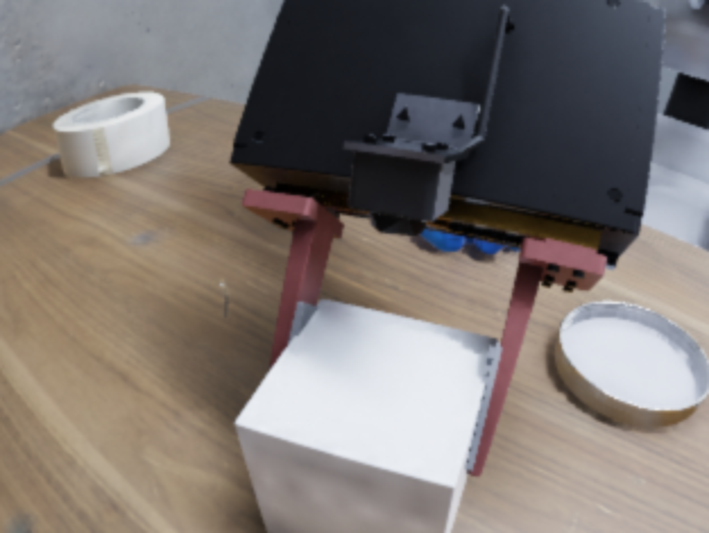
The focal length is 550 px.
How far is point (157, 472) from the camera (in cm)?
21.3
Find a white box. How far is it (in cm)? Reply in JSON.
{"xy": [379, 427], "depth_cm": 15.6}
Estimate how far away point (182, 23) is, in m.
0.737
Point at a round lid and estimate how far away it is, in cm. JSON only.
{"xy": [619, 348], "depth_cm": 28.9}
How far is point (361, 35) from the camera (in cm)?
17.0
